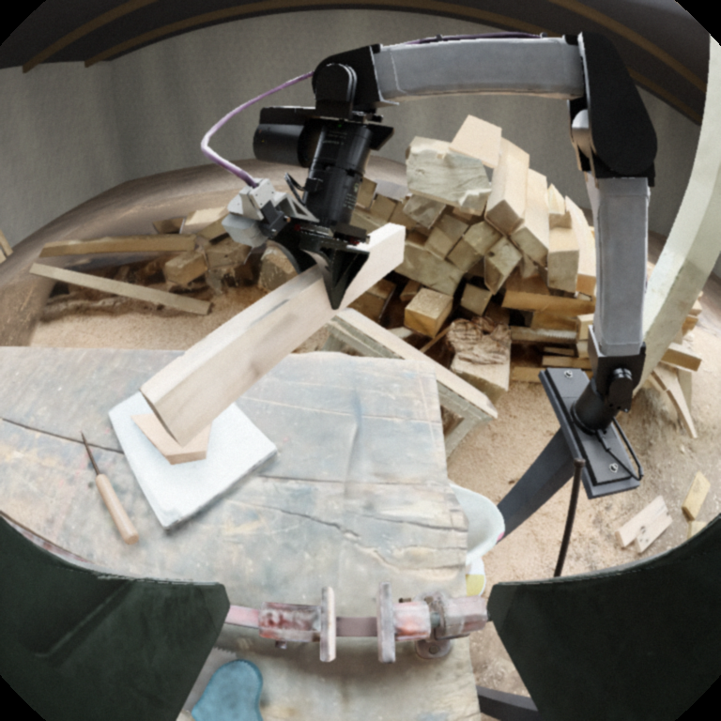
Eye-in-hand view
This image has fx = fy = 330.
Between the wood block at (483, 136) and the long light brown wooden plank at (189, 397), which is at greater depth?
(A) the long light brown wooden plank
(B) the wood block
(B) the wood block

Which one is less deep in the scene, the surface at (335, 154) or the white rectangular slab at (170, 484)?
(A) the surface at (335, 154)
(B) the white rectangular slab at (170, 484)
(A) the surface at (335, 154)

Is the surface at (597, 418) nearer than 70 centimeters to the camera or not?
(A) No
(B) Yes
(B) Yes

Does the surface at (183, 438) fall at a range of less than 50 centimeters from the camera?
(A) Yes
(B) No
(A) Yes

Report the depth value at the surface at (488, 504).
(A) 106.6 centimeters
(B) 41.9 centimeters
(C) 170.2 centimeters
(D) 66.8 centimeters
(B) 41.9 centimeters

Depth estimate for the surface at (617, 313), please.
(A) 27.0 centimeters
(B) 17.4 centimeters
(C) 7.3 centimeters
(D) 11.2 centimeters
(A) 27.0 centimeters

